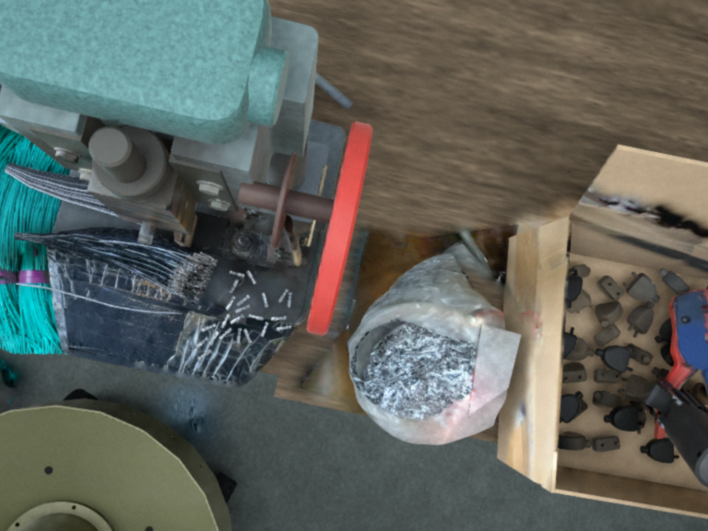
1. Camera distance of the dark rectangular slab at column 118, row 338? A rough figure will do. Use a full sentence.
The camera's distance to the dark rectangular slab at column 118, row 338 comes out to 80 cm.
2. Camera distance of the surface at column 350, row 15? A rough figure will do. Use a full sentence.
The camera's distance to the surface at column 350, row 15 comes out to 93 cm.
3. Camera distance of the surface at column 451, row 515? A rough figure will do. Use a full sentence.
The camera's distance to the surface at column 451, row 515 comes out to 156 cm.
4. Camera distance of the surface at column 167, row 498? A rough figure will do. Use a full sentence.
The camera's distance to the surface at column 167, row 498 comes out to 119 cm.
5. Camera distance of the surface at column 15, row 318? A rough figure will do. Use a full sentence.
The camera's distance to the surface at column 15, row 318 comes out to 82 cm.
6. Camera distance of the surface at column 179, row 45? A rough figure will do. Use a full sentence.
The camera's distance to the surface at column 179, row 45 comes out to 43 cm.
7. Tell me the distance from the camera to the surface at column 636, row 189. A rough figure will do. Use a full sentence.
The camera sees the surface at column 636, row 189 at a depth of 70 cm.
